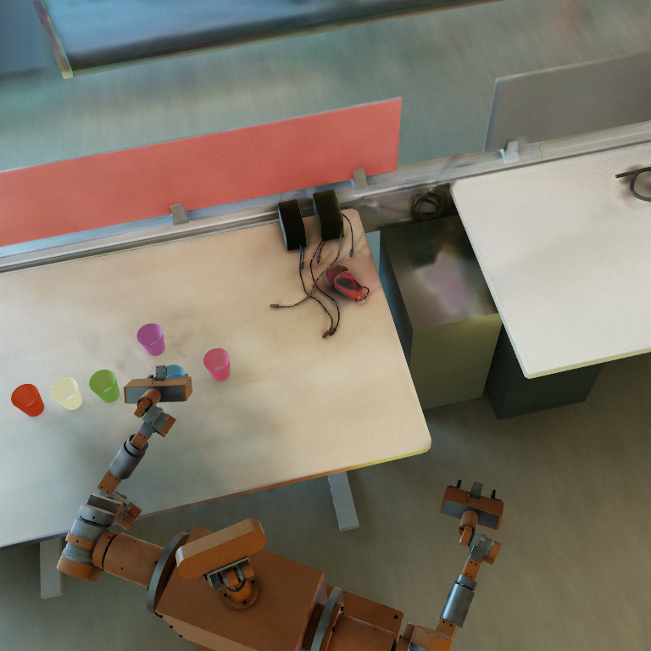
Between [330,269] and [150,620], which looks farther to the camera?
[150,620]

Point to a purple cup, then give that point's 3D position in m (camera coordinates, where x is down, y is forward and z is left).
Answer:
(147, 336), at (0.034, 2.317, 0.534)

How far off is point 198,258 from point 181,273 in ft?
0.246

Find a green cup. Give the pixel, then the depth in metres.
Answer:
(110, 392), 2.180 metres

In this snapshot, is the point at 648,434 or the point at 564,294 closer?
the point at 564,294

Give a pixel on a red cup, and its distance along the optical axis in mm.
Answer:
[34, 403], 2163 mm

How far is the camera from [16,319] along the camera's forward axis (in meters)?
2.411

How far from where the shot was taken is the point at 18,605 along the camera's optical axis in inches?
105.10

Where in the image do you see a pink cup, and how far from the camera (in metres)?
[216, 368], 2.287 metres

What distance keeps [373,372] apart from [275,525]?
0.846 m

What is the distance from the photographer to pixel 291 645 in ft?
4.559

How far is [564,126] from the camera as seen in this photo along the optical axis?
8.483 feet

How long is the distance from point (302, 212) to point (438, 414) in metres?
0.971

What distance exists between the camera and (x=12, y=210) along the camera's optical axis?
235.6 cm

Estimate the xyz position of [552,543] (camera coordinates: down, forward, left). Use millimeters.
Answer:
(762, 2705, -792)

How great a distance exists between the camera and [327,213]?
2459 mm

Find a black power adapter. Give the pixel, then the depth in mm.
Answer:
(328, 218), 2448 mm

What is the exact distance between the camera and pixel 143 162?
2312mm

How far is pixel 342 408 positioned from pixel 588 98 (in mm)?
1290

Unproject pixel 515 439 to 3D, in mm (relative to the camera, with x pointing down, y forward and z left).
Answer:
(430, 2920, -717)

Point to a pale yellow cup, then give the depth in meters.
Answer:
[66,395], 2.251 meters

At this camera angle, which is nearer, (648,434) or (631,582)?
(631,582)

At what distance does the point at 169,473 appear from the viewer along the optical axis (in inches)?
83.33
